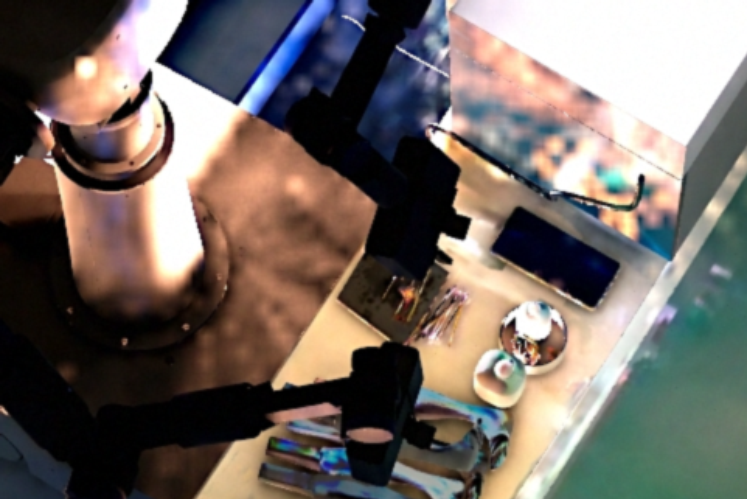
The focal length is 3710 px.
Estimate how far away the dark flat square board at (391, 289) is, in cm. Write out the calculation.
True size ≈ 10.8 cm
Edges: (355, 269), (428, 310)
Size in the image = sqrt((428 - 355)^2 + (310 - 269)^2) = 84 px
Distance from the camera = focal length * true size / size in the image = 3710 * 10.8 / 84 = 477.0 cm
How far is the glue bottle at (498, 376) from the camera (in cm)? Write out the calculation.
True size ≈ 6.6 cm
Edges: (476, 366), (523, 389)
Size in the image = sqrt((523 - 476)^2 + (389 - 366)^2) = 52 px
Distance from the camera = focal length * true size / size in the image = 3710 * 6.6 / 52 = 470.9 cm
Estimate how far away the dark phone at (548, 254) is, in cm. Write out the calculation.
True size ≈ 15.9 cm
Edges: (501, 227), (609, 289)
Size in the image = sqrt((609 - 501)^2 + (289 - 227)^2) = 125 px
Distance from the camera = focal length * true size / size in the image = 3710 * 15.9 / 125 = 471.9 cm
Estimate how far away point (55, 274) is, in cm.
514.3
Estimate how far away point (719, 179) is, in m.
4.716
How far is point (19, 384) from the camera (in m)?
4.149
